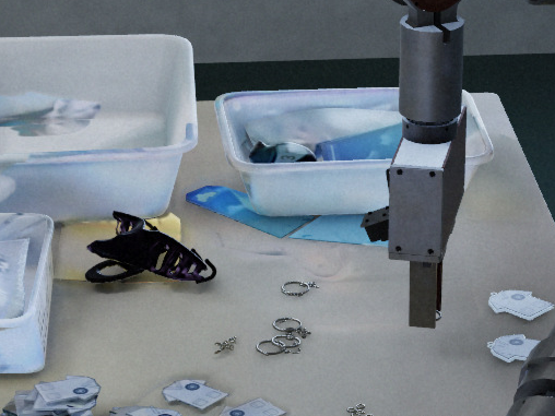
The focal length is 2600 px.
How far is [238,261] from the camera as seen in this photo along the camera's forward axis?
7.916 feet

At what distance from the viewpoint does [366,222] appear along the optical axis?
220.2cm

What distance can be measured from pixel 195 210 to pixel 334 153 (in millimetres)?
147

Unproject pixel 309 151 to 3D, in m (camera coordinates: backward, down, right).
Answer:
(-2.545, -0.056, 0.031)

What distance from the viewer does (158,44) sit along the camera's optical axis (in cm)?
272.4

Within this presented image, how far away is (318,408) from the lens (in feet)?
7.053

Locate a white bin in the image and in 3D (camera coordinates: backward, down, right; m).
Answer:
(118,143), at (-2.667, -0.066, -0.163)

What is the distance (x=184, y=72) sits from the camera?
8.624 ft

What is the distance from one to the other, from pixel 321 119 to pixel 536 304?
0.377 metres

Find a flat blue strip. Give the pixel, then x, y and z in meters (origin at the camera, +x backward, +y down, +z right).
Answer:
(224, 195), at (-2.547, -0.012, -0.052)

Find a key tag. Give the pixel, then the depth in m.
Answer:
[266, 411], 2.138 m

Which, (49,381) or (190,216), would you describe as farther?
(190,216)

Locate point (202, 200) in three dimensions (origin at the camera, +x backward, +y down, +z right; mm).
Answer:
(-2537, -7, -73)

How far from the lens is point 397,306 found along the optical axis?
2.328 m

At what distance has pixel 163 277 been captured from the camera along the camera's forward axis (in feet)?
7.795

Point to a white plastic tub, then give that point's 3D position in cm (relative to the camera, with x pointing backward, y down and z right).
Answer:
[293,191], at (-248.0, -1.6, 1.5)

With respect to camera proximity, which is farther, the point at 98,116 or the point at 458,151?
the point at 98,116

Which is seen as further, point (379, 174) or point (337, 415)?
point (379, 174)

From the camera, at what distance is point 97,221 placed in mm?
2491

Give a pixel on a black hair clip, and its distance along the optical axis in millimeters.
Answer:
[146, 250], 2360 millimeters

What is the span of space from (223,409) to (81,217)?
1.328 ft

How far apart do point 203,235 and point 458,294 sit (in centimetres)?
26.5
